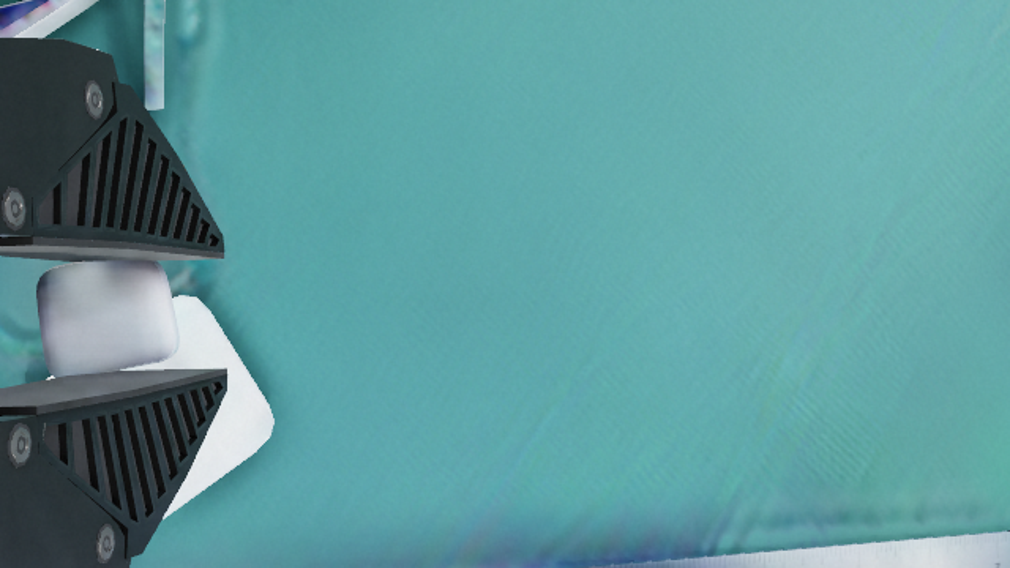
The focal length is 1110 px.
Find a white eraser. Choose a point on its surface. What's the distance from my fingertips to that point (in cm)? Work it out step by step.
Where the fingertips would meet: at (154, 315), depth ≈ 20.9 cm
White eraser: at (84, 324), depth ≈ 20.3 cm
Ahead = object depth - fingertip depth = 20.3 - 20.9 = -0.6 cm
Right of the fingertips ≈ -1.1 cm
Down from the fingertips ≈ 0.1 cm
Straight-line distance = √(ahead² + right² + down²) = √((-0.6)² + (-1.1)² + 0.1²) = 1.3 cm
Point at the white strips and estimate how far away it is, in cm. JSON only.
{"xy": [157, 10], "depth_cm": 24.9}
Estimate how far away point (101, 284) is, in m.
0.204
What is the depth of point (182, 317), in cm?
24.7
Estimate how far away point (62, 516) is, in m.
0.150
